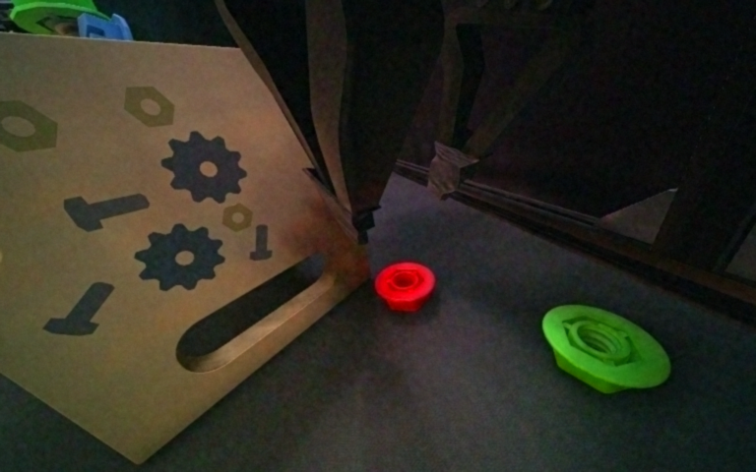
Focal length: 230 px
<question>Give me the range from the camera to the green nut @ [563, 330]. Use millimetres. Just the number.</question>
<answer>91</answer>
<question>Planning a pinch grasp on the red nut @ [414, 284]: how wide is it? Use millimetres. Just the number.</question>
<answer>30</answer>
